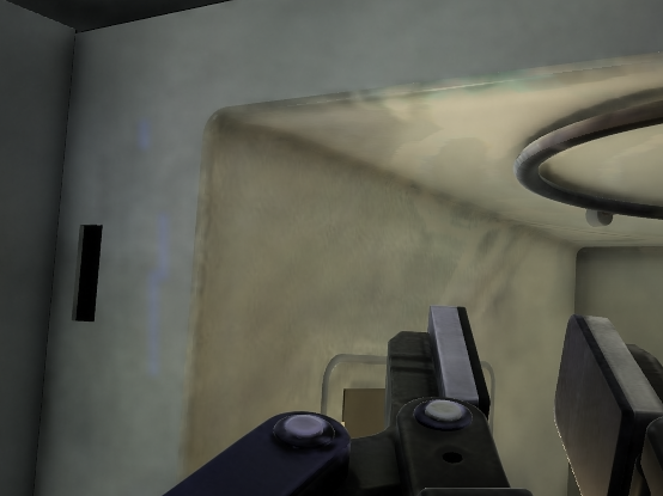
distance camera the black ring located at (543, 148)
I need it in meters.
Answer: 0.218 m
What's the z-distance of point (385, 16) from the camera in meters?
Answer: 0.198 m
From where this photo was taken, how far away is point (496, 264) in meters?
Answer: 0.366 m
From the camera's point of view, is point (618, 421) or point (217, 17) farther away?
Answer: point (217, 17)
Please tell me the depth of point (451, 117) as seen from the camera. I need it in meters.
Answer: 0.218 m
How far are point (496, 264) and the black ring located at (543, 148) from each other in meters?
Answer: 0.152 m
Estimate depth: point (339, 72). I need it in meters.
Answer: 0.203 m
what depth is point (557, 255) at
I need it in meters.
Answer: 0.424 m
